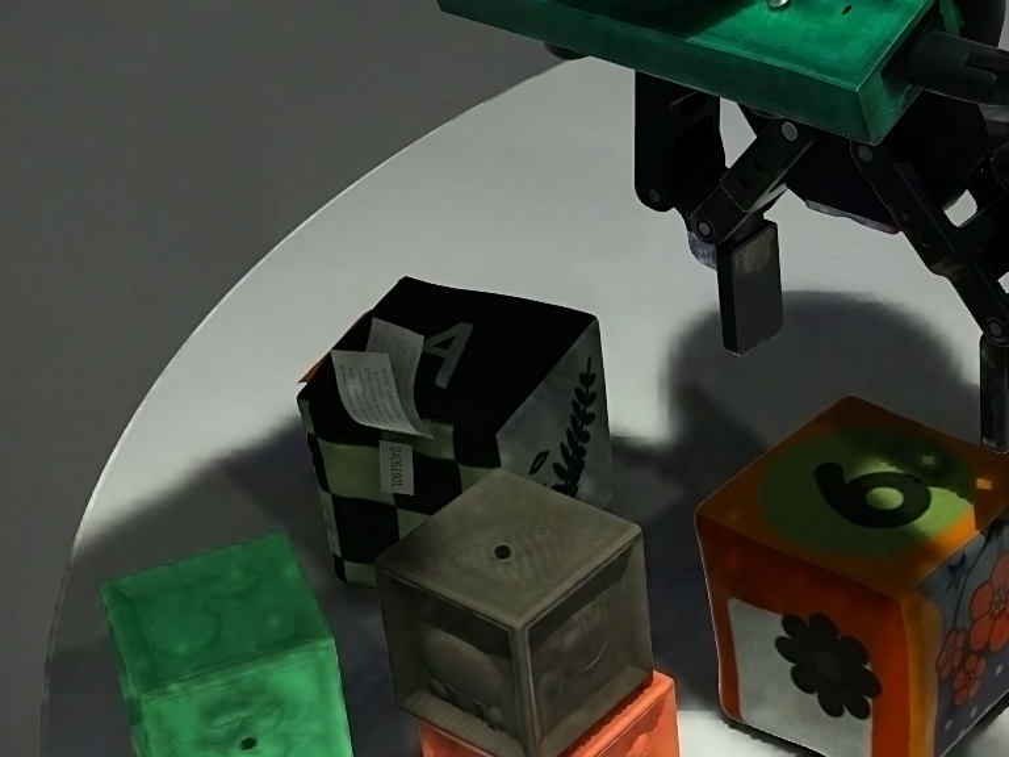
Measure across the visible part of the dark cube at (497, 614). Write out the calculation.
Physical size ≈ 7.5 cm
Endpoints: (382, 624), (647, 602)
Apparent size = √((647 − 382)² + (624 − 602)²) = 266 px
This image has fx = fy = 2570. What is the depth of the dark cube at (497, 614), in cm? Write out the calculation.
Distance = focal length × physical size / apparent size = 2570 × 7.5 / 266 = 72.5 cm
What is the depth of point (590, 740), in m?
0.721
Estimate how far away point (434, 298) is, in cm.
87.6
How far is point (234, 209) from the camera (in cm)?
144.8
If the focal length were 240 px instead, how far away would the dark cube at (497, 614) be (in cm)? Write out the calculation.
Distance = focal length × physical size / apparent size = 240 × 7.5 / 266 = 6.8 cm
